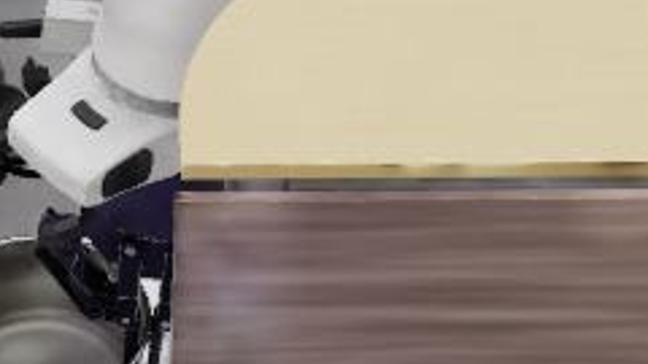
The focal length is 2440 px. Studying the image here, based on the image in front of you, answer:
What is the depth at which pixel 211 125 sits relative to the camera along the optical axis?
3.265 ft

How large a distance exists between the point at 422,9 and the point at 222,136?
0.390ft

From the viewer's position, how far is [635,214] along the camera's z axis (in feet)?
3.302

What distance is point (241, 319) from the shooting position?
40.71 inches

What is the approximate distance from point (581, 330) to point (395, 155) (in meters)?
0.129

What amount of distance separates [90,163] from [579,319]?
277 millimetres

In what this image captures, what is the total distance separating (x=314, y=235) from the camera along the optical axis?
39.40 inches

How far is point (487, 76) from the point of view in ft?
3.371

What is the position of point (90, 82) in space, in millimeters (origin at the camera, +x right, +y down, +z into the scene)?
(-118, -50, 1229)

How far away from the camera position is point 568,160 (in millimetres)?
995

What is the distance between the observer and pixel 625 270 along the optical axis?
103.1 centimetres

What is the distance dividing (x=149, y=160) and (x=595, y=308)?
270 millimetres

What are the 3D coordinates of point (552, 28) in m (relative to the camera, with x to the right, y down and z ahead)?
(0.097, -0.066, 1.052)

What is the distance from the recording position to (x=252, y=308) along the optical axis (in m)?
1.030

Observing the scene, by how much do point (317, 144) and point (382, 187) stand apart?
4.2 centimetres

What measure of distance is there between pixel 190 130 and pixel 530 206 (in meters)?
0.142

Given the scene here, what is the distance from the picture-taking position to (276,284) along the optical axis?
1020 millimetres

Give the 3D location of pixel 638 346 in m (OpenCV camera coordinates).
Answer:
(0.137, 0.072, 1.066)
